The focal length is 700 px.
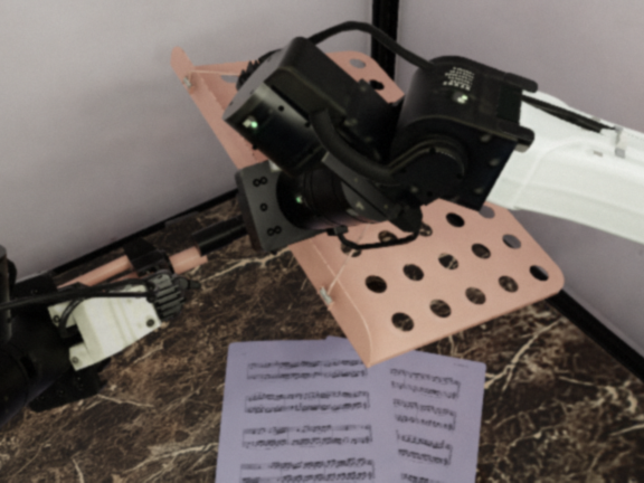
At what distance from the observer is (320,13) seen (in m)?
1.054

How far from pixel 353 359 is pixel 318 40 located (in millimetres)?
491

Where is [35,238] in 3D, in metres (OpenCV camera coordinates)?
(-0.411, -0.004, 1.002)

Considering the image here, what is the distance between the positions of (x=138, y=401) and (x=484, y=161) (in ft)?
2.024

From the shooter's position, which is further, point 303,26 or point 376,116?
point 303,26

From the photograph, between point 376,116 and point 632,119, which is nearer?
point 376,116

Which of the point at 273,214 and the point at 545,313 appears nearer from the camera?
the point at 273,214

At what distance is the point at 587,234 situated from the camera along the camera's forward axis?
944 mm

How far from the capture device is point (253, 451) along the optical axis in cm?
81.2

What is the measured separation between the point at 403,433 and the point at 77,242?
1.840 ft

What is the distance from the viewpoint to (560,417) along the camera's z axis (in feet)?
2.743

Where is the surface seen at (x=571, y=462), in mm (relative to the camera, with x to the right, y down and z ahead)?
(285, 251, 796)

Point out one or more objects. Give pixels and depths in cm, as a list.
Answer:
- pink music stand (386, 263): 63.7 cm

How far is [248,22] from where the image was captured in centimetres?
99.1

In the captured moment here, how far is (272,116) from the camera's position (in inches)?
16.49

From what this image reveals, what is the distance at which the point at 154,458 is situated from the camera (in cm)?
81.0

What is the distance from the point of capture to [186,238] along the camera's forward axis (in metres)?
1.061

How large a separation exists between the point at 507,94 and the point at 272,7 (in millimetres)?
664
